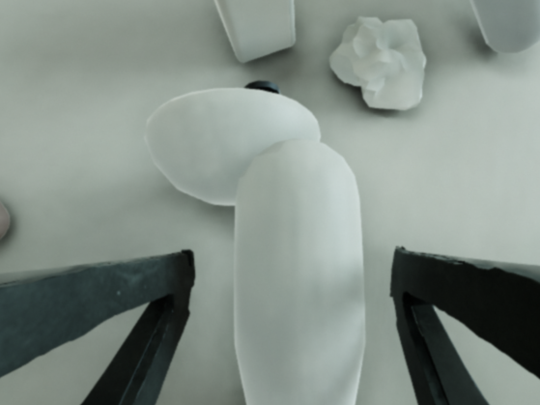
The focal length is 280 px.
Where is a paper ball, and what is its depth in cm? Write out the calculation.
Pixel: (377, 58)
Edges: (329, 60), (424, 65)
Size in the image = sqrt((424 - 329)**2 + (65 - 60)**2) = 95 px
Real size ~ 4.1 cm
Depth = focal length * real size / size in the image = 280 * 4.1 / 95 = 12.1 cm
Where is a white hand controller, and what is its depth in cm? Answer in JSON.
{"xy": [242, 127], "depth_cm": 7.0}
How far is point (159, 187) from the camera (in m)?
0.122
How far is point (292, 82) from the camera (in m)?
0.132
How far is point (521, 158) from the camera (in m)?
0.126
